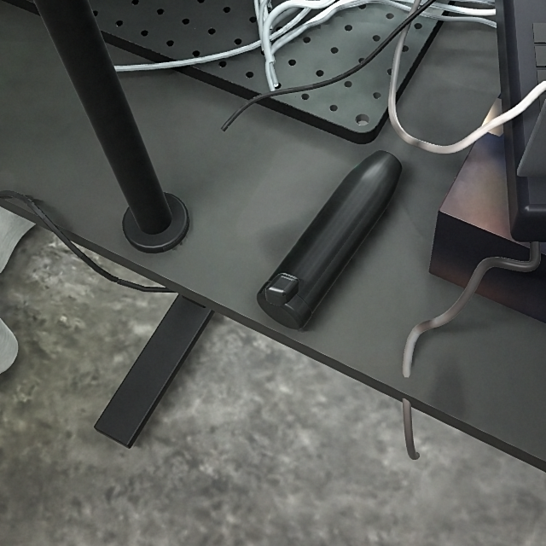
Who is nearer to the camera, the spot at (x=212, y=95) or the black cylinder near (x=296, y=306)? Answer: black cylinder near (x=296, y=306)
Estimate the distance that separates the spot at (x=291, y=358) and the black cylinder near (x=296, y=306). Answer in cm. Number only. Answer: 106.4
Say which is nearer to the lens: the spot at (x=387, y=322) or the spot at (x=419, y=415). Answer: spot at (x=387, y=322)
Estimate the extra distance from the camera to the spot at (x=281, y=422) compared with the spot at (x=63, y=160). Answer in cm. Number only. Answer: 89.2
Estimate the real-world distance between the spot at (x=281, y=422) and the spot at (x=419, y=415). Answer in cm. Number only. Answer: 23.8
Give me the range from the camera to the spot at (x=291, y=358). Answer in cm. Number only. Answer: 170.8
